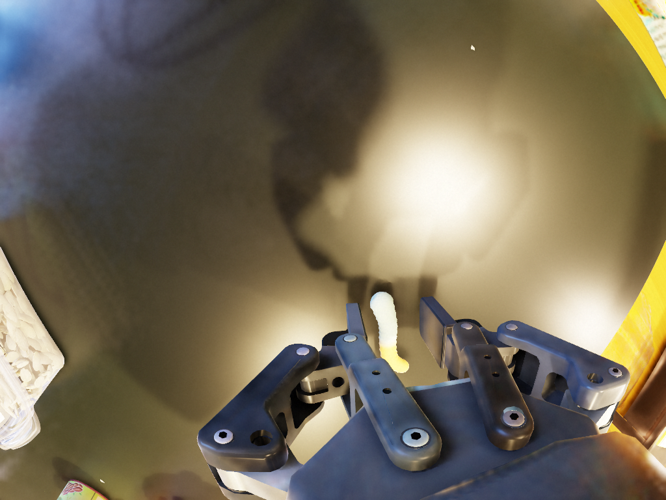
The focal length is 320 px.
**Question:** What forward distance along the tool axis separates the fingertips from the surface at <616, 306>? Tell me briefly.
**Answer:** 0.9cm or so.

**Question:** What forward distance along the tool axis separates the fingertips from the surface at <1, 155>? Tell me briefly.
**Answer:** 0.9cm or so.

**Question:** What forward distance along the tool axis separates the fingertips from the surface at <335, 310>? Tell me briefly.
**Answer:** 0.9cm or so.

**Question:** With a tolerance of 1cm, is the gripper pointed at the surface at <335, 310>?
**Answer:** No

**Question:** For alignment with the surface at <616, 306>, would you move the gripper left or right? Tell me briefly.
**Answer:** Right, no doubt.

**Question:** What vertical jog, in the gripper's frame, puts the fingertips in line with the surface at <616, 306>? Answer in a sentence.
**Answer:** Go 1.4cm down.

